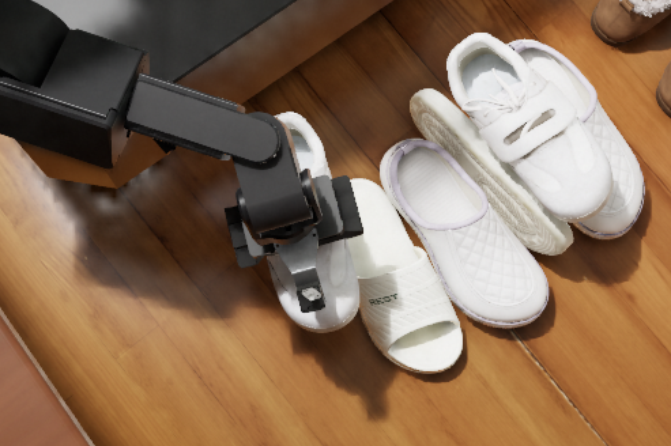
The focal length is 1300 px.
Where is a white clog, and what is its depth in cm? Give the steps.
Location: (423, 178)
Edges: (392, 147), (526, 323)
Span in the image = √((526 - 392)² + (323 - 147)²) = 221 px
Real span ≈ 26.6 cm
Distance from the camera = focal length × real span / span in the image = 1300 × 26.6 / 221 = 156.5 cm
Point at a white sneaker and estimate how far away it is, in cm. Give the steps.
Location: (482, 78)
Edges: (457, 44), (604, 205)
Span in the image = √((604 - 457)² + (205 - 44)²) = 218 px
Real span ≈ 25.1 cm
Distance from the camera = focal length × real span / span in the image = 1300 × 25.1 / 218 = 149.7 cm
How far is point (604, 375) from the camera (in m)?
1.585
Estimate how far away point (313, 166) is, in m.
1.440
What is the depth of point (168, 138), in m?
1.259
